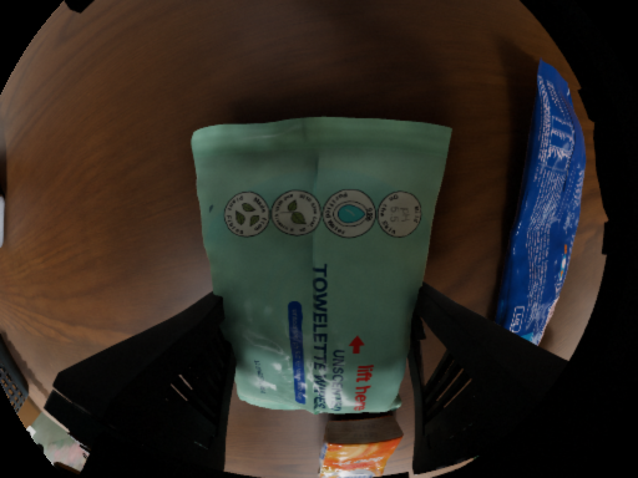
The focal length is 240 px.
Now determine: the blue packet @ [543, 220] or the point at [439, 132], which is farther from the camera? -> The blue packet @ [543, 220]
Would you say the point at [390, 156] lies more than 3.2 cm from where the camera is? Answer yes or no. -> Yes
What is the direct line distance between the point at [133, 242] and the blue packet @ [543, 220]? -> 21.7 cm
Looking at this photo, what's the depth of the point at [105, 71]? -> 7.5 cm
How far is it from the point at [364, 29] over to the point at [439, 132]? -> 6.4 cm
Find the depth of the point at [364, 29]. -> 7.8 cm
